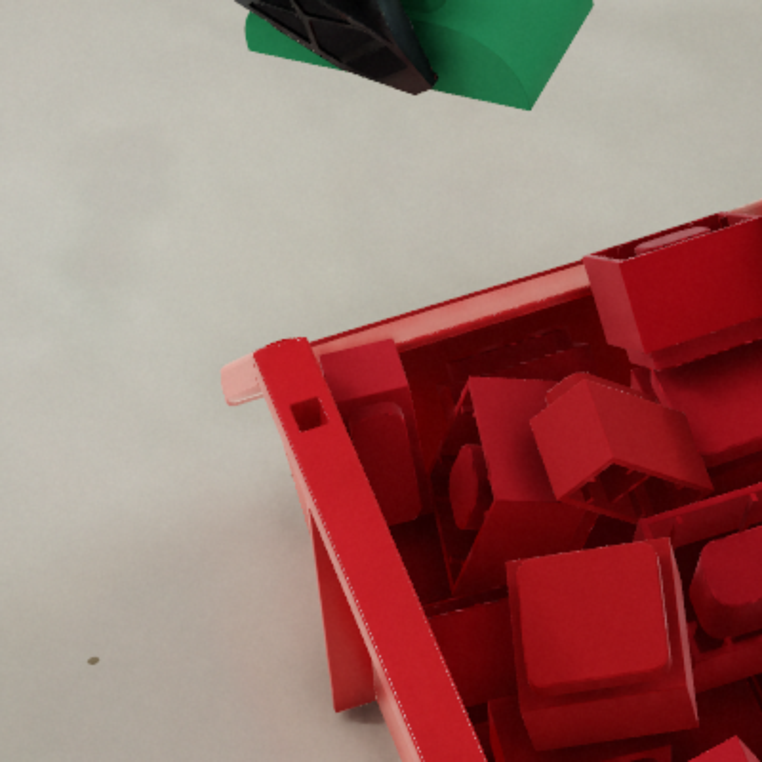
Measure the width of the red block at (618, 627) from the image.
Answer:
Something like 1.3 inches.
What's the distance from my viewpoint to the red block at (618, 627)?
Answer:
Around 26.9 inches.
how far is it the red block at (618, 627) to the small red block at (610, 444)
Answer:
It's about 1.6 inches.
